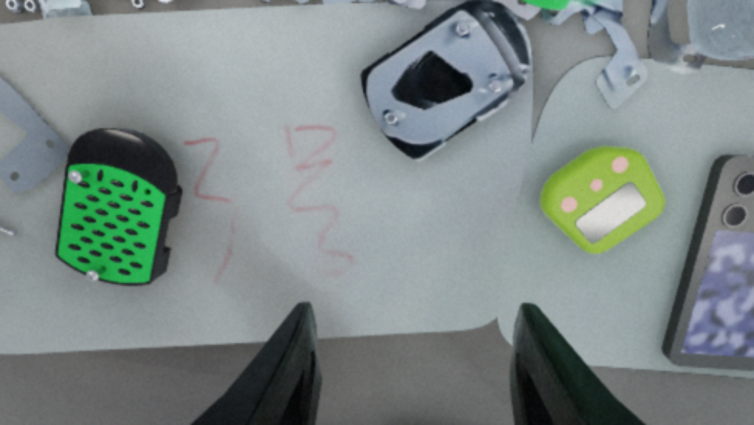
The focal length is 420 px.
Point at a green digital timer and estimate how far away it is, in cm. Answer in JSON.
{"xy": [600, 190], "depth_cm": 27.6}
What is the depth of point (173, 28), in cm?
26.5
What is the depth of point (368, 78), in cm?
25.5
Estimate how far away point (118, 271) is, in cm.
28.8
